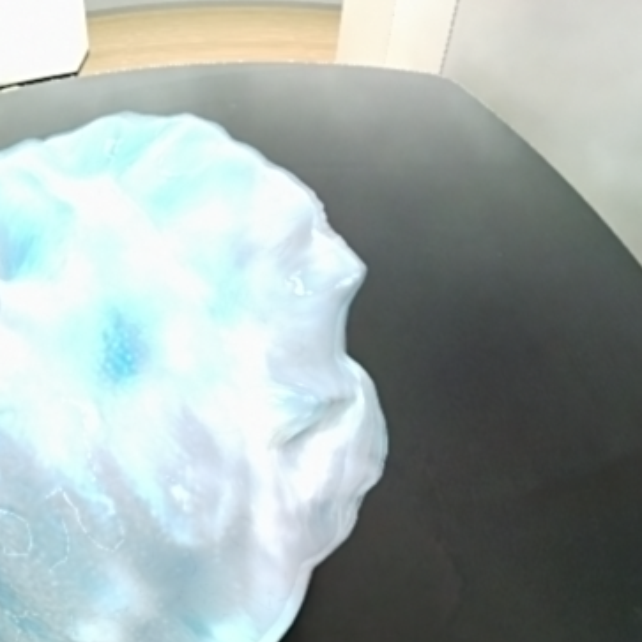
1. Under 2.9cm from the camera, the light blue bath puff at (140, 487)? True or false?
false
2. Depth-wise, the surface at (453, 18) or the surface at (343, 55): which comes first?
It looks like the surface at (453, 18) is nearer.
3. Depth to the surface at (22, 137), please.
The surface at (22, 137) sits about 28.9cm away.
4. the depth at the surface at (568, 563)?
Somewhere near 14.4cm.
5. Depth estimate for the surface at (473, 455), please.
It's about 16.9cm away.
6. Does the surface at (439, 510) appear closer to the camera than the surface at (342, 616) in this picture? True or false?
false
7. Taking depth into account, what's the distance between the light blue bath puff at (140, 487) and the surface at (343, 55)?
The distance is about 132.4cm.
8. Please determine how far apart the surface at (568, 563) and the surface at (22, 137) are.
Best guess: 42.1cm.
